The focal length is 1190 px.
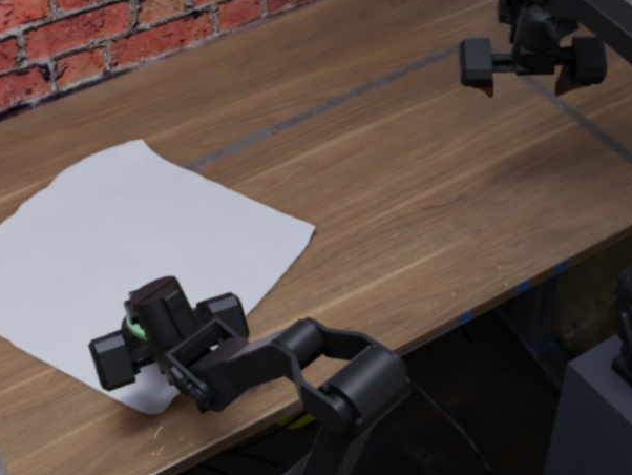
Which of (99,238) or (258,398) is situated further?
(99,238)

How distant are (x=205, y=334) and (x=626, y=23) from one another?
1.879ft

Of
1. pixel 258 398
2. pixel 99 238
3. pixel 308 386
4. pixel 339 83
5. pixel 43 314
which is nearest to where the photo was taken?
pixel 308 386

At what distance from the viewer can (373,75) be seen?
200.3 cm

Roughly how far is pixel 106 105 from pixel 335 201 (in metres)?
0.438

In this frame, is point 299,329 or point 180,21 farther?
point 180,21

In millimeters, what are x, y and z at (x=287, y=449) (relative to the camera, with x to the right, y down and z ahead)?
(-61, 446, 2517)

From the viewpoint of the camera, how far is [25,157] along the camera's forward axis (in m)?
1.867

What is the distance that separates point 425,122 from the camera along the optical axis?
6.280 feet

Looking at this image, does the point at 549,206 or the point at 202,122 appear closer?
the point at 549,206

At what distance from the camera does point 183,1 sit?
1.988 m

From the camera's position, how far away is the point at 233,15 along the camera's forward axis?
2072mm

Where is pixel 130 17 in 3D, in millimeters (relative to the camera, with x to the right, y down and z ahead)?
(-303, -359, 1951)

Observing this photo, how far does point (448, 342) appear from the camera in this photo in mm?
2718

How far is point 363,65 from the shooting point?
2022mm

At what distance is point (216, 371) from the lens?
48.44 inches

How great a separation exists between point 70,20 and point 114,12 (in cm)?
7.6

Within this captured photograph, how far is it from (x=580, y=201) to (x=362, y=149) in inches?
13.49

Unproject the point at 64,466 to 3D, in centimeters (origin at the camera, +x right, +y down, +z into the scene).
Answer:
(-30.8, 28.0, 146.1)

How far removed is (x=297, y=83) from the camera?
198.9 cm

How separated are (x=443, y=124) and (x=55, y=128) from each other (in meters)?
0.622

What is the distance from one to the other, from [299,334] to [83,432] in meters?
0.502

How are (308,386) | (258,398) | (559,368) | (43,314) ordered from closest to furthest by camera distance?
1. (308,386)
2. (258,398)
3. (43,314)
4. (559,368)
